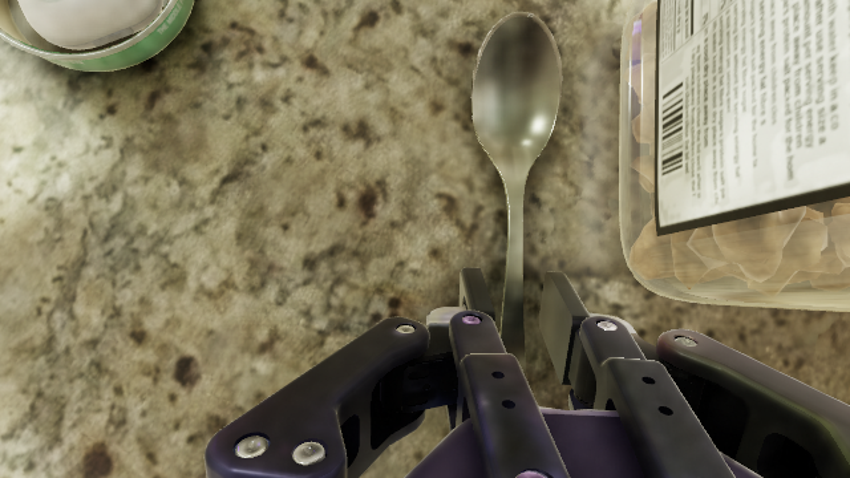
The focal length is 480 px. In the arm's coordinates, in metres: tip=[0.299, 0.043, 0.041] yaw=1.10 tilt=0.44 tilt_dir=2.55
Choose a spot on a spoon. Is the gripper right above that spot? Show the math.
Spoon: pixel (523, 81)
Going straight down, the gripper lands at: (502, 296)
Offset right in the picture ≈ 0.004 m
Offset up in the picture ≈ 0.082 m
Picture right, in the arm's axes = (cos(yaw), sin(yaw)) = (cos(1.10), sin(1.10)) = (0.454, 0.891)
Picture up, in the arm's axes = (-sin(yaw), cos(yaw)) = (-0.891, 0.454)
Move = offset right × picture right + offset up × picture up = 0.004 × (0.454, 0.891) + 0.082 × (-0.891, 0.454) = (-0.071, 0.041) m
Target = tip + move = (0.299, 0.043) + (-0.071, 0.041) = (0.228, 0.084) m
Length of the move = √((-0.071)² + 0.041²) = 0.082 m
Lined up (within 0.02 m)? 0.082 ≥ 0.02, so no
